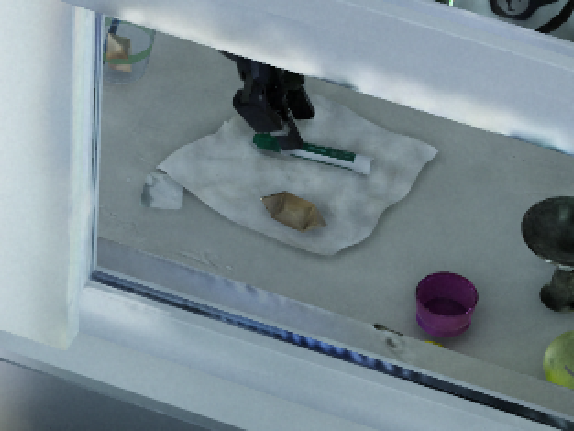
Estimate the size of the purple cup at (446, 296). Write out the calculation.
True size ≈ 6.4 cm
Opposite edges: (446, 271), (446, 337)
Size in pixels = 337 − 271 = 66 px
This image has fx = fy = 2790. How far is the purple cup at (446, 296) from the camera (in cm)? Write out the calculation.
Distance = focal length × true size / size in pixels = 2790 × 6.4 / 66 = 270.5 cm
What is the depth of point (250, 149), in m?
2.748
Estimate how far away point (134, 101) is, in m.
2.800
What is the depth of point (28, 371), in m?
2.437
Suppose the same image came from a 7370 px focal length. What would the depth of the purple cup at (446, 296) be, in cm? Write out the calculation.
Distance = focal length × true size / size in pixels = 7370 × 6.4 / 66 = 714.7 cm
